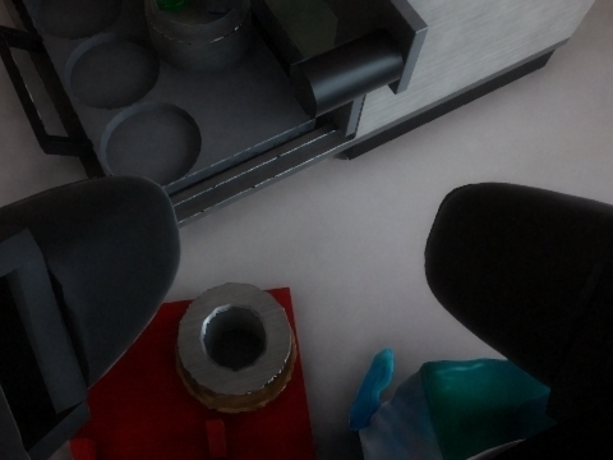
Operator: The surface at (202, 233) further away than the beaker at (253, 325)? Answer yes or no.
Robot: yes
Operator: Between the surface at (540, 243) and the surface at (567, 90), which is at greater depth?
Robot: surface at (567, 90)
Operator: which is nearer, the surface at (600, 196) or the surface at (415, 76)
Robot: surface at (415, 76)
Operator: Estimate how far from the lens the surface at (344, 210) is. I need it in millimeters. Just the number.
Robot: 281
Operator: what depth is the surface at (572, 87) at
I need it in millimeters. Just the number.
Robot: 317
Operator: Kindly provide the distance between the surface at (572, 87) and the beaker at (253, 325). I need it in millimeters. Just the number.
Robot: 211
